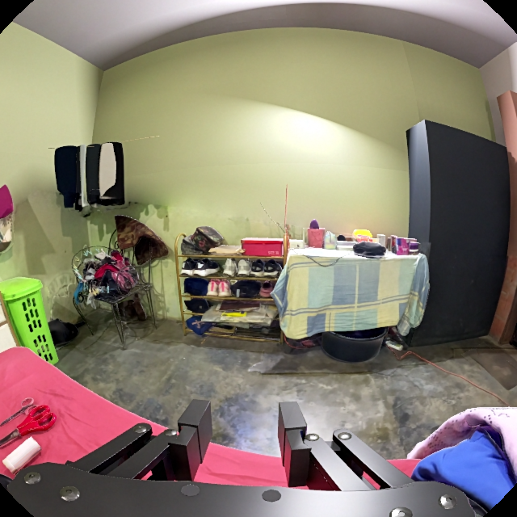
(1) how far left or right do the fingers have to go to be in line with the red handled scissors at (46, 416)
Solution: 0.301 meters to the left
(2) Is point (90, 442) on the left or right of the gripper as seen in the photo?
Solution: left
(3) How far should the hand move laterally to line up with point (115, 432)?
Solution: 0.181 meters to the left
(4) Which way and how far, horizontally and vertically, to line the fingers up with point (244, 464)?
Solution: 0.010 meters to the left, 0.138 meters down
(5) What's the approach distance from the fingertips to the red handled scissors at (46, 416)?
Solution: 0.129 meters
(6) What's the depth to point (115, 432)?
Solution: 0.207 meters
